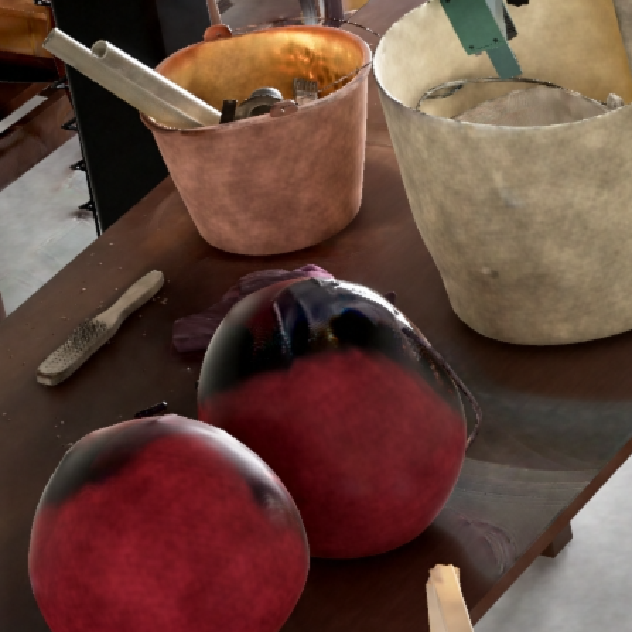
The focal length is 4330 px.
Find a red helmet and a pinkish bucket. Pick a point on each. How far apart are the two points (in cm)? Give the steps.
Red helmet: pixel (373, 446), depth ≈ 422.4 cm
Pinkish bucket: pixel (308, 167), depth ≈ 477.4 cm
Offset across the image ≈ 31.6 cm
Depth offset = 477.4 - 422.4 = 55.0 cm
Total distance = √(offset across the image² + depth offset²) = √(31.6² + 55.0²) = 63.4 cm
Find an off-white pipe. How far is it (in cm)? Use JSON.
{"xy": [132, 71], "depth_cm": 463.7}
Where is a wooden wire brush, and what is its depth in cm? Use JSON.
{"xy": [55, 366], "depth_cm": 467.3}
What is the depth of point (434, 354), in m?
4.277
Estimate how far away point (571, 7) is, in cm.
471.1
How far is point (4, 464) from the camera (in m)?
4.548
